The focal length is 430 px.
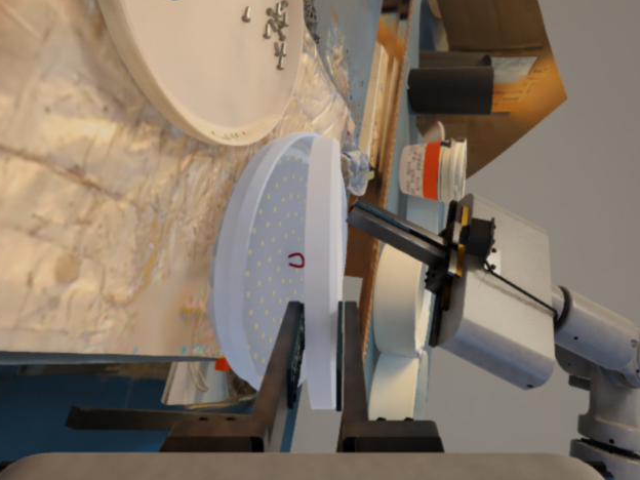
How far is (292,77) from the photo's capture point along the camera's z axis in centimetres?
28.5

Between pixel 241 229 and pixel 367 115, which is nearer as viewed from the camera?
pixel 241 229

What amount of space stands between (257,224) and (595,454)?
398 millimetres

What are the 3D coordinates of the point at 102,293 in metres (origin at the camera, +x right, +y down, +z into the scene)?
(-0.089, 0.021, 0.187)

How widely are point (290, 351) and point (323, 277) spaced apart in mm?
40

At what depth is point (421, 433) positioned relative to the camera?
4.88 inches

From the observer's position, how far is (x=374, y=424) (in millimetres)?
128

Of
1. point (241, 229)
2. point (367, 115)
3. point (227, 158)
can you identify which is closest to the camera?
point (241, 229)

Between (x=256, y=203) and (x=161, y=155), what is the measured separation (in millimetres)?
52

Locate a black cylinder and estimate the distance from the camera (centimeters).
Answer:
[429, 95], 75.4 centimeters

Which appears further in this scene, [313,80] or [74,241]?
[313,80]

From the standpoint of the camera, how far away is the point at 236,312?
0.23 m

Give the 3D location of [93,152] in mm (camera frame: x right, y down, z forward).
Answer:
(-88, -35, 174)

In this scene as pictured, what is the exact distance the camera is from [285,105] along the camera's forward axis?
0.28 meters

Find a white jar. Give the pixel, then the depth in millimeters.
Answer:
[433, 177], 727 millimeters

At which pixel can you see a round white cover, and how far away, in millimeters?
(317,287), 208 millimeters

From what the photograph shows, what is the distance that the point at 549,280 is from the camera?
15.31 inches

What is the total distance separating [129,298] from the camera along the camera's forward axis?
0.20 metres

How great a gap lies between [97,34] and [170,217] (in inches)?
3.43

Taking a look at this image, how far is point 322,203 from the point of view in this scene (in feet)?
0.70
